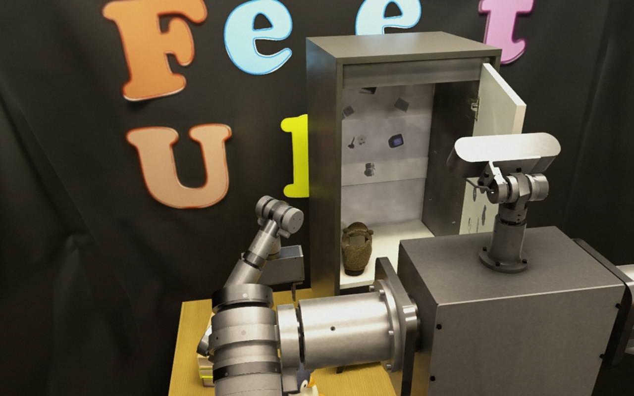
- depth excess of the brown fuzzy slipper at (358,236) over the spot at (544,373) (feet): 2.7
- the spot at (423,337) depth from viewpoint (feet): 2.3
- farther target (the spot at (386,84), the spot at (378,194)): spot at (378,194)
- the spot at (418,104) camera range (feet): 4.9
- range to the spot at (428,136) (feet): 5.1
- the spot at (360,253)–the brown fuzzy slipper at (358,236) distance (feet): 0.7
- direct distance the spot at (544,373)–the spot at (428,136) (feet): 3.0
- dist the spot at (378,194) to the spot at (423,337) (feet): 3.0
